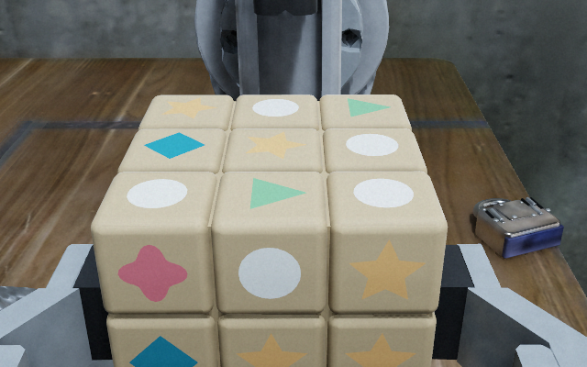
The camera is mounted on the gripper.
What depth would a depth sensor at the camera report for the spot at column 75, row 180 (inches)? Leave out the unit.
24.2
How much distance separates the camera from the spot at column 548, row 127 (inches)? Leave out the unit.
37.7
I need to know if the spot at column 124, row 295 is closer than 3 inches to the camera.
No
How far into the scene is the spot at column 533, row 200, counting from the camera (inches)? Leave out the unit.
20.9
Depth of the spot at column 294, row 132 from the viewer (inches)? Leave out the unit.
5.3
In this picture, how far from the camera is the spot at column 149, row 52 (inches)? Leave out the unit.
36.3
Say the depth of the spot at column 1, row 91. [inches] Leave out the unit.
32.1
